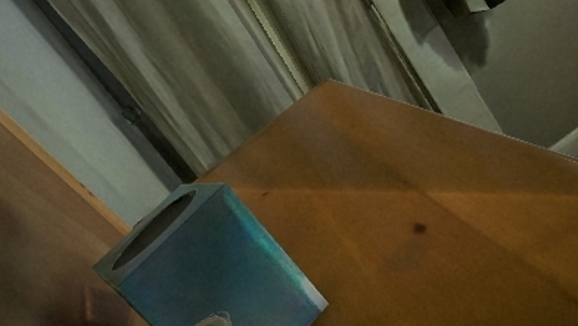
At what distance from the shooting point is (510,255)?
34.6 cm

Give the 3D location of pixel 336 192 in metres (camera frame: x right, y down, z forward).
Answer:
(0.051, 0.033, 0.597)

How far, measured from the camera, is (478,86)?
1904 millimetres

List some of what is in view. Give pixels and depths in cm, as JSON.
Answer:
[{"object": "blue tissue box", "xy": [227, 244], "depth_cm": 38.7}]

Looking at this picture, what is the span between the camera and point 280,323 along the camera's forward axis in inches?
15.90

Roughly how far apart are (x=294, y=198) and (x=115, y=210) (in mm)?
548

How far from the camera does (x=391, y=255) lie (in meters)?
0.427

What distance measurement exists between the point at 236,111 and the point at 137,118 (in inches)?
12.53

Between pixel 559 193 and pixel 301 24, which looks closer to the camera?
pixel 559 193

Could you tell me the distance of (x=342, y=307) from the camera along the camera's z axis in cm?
40.9

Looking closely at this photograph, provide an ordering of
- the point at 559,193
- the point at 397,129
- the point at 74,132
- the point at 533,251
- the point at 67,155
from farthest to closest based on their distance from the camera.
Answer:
the point at 74,132 → the point at 67,155 → the point at 397,129 → the point at 559,193 → the point at 533,251

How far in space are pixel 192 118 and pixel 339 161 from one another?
111.6 centimetres

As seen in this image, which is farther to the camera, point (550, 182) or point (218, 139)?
point (218, 139)

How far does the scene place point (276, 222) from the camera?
0.637 meters

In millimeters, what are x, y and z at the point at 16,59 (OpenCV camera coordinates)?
(-587, -223, 1138)

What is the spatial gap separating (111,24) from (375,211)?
1351 millimetres

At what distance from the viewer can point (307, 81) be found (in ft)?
5.736

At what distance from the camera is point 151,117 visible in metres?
1.677
